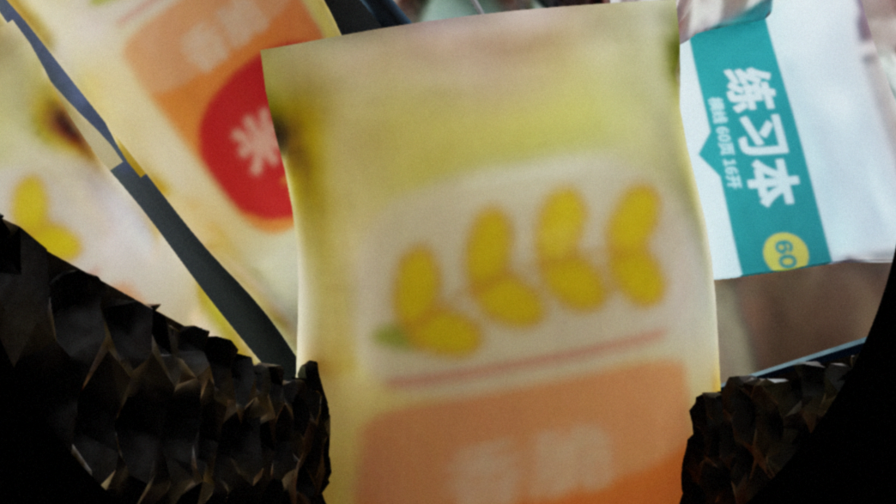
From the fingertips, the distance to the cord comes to 101 mm.
